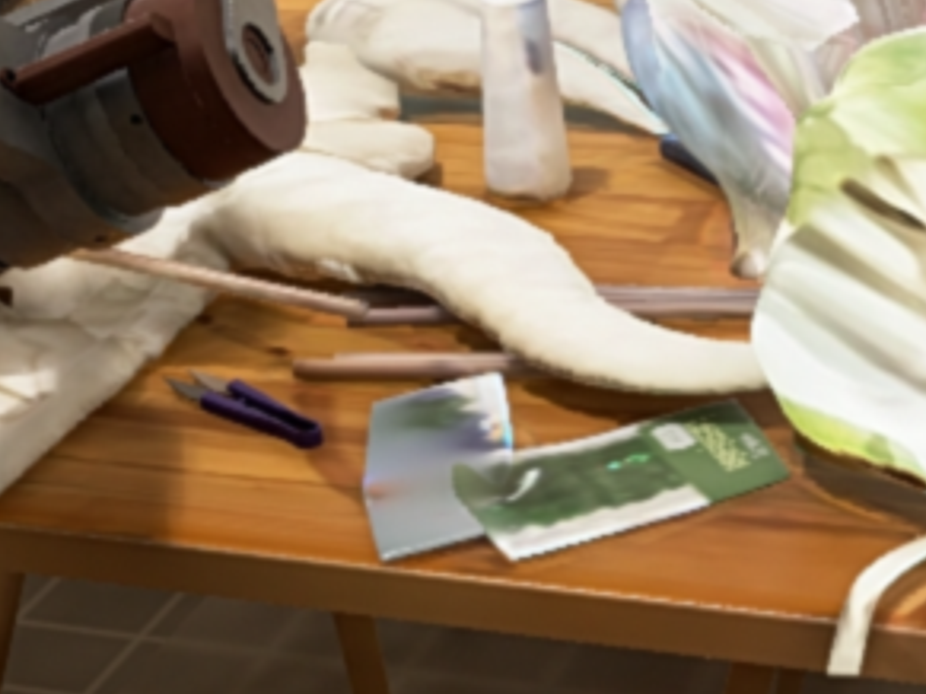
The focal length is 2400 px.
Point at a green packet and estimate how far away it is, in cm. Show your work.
Position in the image: (736, 463)
Edges: (472, 515), (769, 444)
Apparent span = √((769 − 472)² + (515 − 444)²) = 305 px
Actual span ≈ 13.6 cm
Distance = focal length × actual span / apparent span = 2400 × 13.6 / 305 = 107.0 cm
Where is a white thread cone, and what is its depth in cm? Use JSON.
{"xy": [536, 179], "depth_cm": 132.4}
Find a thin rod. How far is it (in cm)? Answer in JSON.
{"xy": [182, 272], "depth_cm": 115.1}
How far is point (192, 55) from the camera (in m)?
0.831
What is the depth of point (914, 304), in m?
1.026
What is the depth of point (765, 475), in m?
1.030
